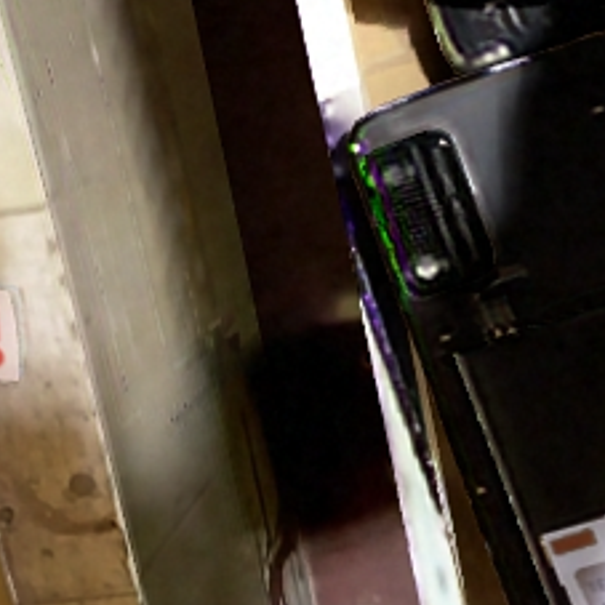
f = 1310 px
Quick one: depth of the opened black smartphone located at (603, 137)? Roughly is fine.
24 cm
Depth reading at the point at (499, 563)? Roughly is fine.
26 cm
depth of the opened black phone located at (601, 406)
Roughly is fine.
25 cm
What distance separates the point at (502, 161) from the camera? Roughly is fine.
24 cm
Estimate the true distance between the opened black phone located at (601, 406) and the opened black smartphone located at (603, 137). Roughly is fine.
5 cm
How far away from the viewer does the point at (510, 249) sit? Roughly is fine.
24 cm
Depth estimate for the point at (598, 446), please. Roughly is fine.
25 cm
